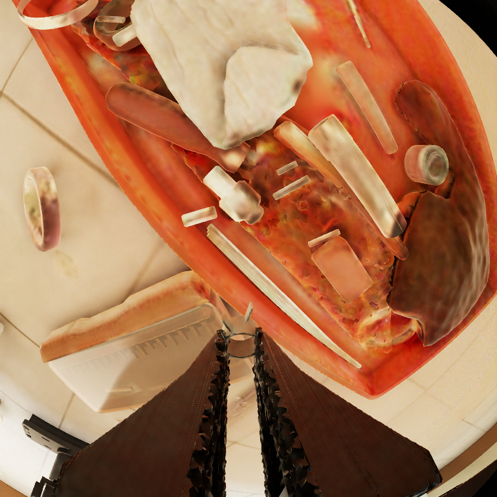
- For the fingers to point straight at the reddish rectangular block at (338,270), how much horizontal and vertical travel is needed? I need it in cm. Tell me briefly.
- Correction is 6 centimetres to the right and 1 centimetre up.
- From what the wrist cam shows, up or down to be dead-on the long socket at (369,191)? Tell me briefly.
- Camera frame says up.
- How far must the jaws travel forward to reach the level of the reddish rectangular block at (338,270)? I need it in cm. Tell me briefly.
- Still 5 centimetres.
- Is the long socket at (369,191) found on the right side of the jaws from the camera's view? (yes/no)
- Yes
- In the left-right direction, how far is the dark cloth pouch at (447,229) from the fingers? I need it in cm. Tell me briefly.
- 14 centimetres to the right, more or less.
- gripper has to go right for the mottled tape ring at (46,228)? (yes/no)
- No
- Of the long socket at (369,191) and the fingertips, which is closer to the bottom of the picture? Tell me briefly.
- The fingertips are nearer the bottom of the picture than the long socket at (369,191).
